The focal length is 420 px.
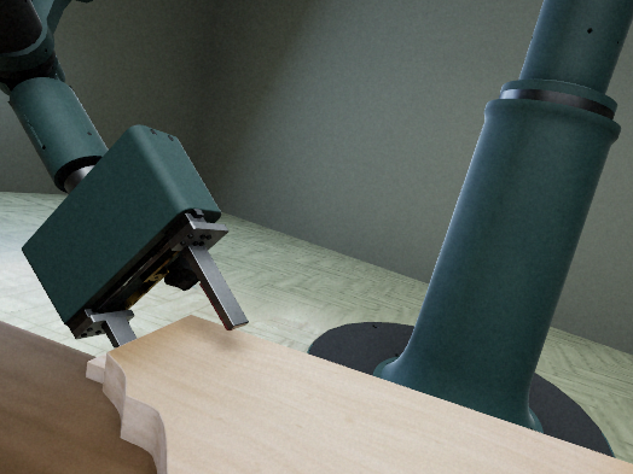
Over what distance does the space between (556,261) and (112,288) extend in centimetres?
44.7

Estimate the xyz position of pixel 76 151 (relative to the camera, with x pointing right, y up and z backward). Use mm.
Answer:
(-179, 62, -346)

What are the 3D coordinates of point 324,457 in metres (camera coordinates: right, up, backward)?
(0.005, -0.117, -0.210)

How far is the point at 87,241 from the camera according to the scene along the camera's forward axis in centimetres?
33.1

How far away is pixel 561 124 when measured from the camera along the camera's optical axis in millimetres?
430

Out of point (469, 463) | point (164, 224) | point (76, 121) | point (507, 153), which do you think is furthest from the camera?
point (507, 153)

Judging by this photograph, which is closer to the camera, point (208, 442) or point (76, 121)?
point (208, 442)

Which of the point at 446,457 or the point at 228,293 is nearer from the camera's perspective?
the point at 446,457

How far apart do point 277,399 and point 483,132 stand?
1.352 feet

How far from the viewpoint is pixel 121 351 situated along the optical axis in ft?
0.914

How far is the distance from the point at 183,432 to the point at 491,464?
0.176 m

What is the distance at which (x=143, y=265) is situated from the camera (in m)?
0.319

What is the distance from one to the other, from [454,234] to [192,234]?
13.23 inches

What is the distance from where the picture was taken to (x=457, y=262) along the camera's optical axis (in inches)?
19.52

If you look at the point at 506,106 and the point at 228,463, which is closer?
the point at 228,463

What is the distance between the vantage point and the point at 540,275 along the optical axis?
0.451m

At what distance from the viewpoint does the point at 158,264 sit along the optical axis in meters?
0.332

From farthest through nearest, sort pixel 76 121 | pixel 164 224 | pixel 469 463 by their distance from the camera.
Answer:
1. pixel 76 121
2. pixel 164 224
3. pixel 469 463

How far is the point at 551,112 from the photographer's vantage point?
1.408ft

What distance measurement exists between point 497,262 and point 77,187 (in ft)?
1.342

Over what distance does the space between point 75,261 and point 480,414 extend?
1.059ft

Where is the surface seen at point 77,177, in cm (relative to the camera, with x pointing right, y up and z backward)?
(-17.8, 4.2, -34.4)

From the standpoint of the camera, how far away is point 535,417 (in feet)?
1.812
